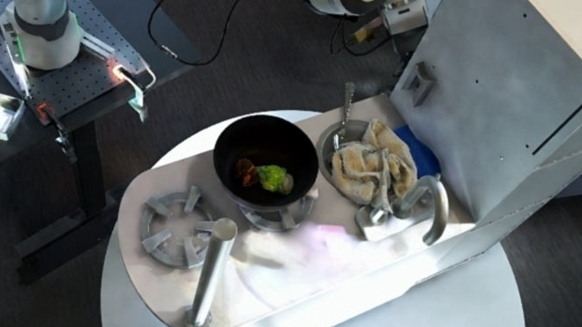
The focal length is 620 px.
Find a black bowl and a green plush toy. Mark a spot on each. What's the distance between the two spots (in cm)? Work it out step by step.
Black bowl: at (284, 137), depth ≈ 104.7 cm
Green plush toy: at (272, 180), depth ≈ 100.5 cm
Gap across the image ≈ 7.4 cm
Depth gap = 104.7 - 100.5 = 4.2 cm
Distance = √(gap across the image² + depth gap²) = √(7.4² + 4.2²) = 8.5 cm
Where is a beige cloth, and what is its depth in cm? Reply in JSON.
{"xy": [368, 167], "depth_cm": 105.7}
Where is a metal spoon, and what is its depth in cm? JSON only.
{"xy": [342, 138], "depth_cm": 113.9}
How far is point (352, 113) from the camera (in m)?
1.17
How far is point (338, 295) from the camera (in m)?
1.07
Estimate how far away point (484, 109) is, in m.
0.96
